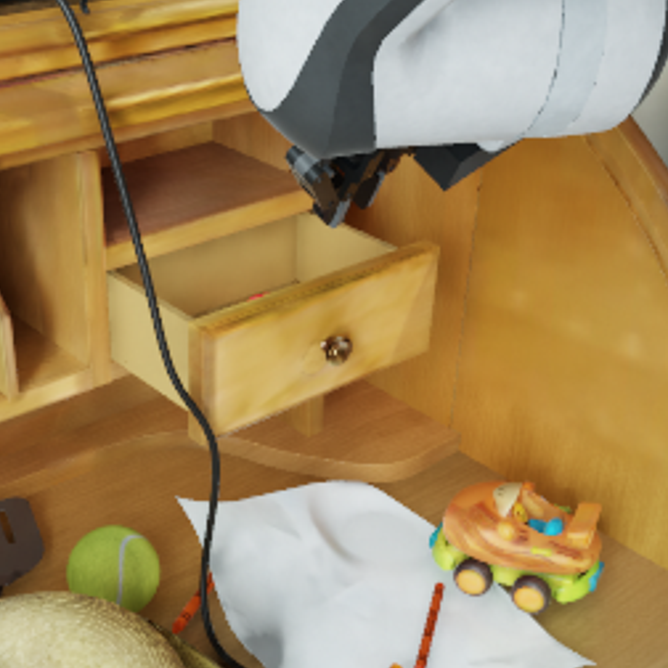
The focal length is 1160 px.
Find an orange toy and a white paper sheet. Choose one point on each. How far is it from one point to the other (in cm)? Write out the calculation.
Orange toy: pixel (547, 536), depth: about 83.7 cm
White paper sheet: pixel (308, 603), depth: about 83.9 cm
Gap in the image plane: about 17.8 cm
Depth gap = 83.9 - 83.7 = 0.2 cm
Straight-line distance = sqrt(gap in the image plane^2 + depth gap^2) = sqrt(17.8^2 + 0.2^2) = 17.8 cm
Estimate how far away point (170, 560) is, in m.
0.89
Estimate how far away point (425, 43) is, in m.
0.44
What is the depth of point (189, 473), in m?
0.99
